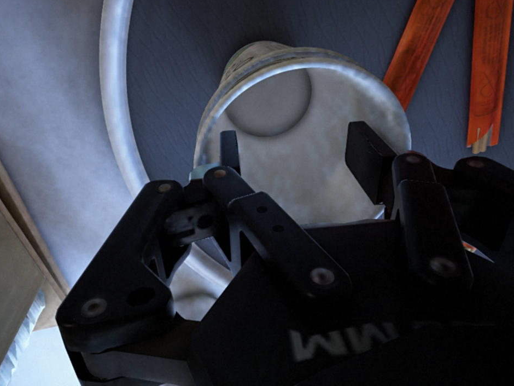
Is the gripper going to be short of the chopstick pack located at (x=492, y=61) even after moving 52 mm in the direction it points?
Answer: yep
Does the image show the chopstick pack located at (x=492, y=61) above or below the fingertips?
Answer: above
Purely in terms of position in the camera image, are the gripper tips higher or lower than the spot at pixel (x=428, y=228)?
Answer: higher
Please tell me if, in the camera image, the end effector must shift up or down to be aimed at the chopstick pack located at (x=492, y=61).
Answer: up
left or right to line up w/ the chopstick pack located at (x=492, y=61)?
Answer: right
